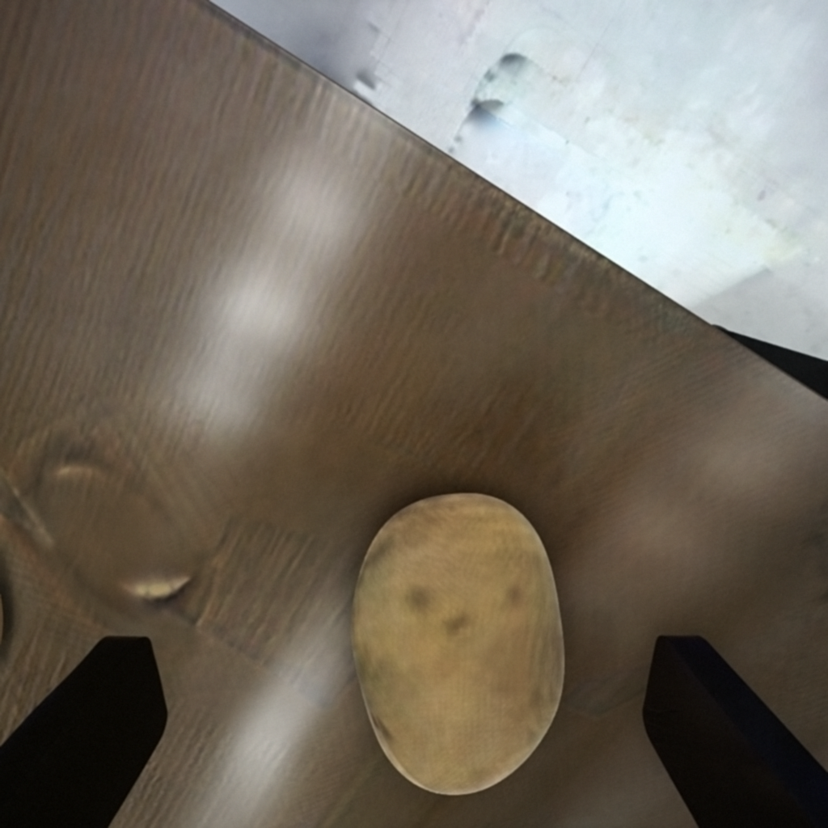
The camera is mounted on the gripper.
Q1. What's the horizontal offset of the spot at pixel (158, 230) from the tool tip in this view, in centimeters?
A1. 4.8 to the left

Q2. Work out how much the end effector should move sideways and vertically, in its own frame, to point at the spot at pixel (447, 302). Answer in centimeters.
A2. 0.7 to the right, 6.3 up

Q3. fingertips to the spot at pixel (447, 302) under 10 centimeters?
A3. Yes.

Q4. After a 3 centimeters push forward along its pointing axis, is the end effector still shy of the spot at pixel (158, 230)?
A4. No.

